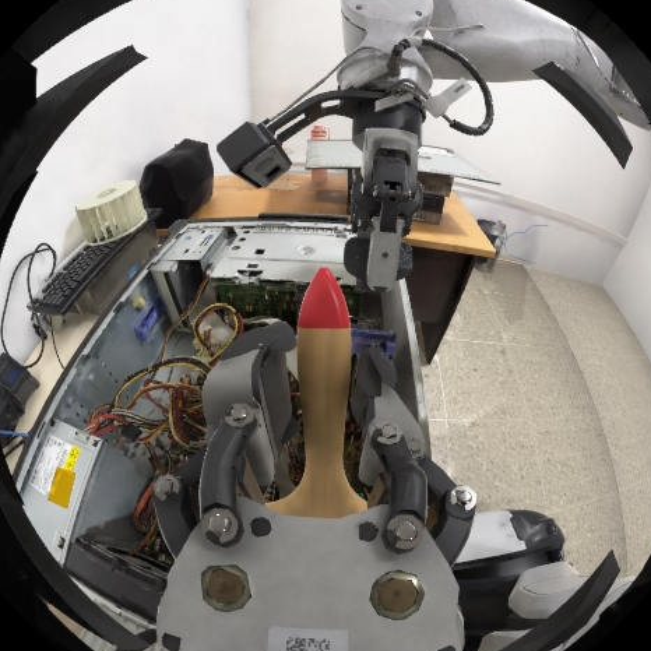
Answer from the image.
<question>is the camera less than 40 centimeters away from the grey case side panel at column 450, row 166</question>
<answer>no</answer>
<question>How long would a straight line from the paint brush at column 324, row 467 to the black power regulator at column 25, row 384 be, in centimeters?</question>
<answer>It comes to 69 centimeters.</answer>
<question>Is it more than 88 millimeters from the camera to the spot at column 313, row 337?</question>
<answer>yes</answer>
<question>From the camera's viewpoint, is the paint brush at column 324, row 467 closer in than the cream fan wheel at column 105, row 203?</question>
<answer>yes</answer>
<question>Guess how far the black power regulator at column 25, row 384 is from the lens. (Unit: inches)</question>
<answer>Roughly 15 inches from the viewpoint.</answer>
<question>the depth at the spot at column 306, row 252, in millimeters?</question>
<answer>Around 462 millimeters.</answer>
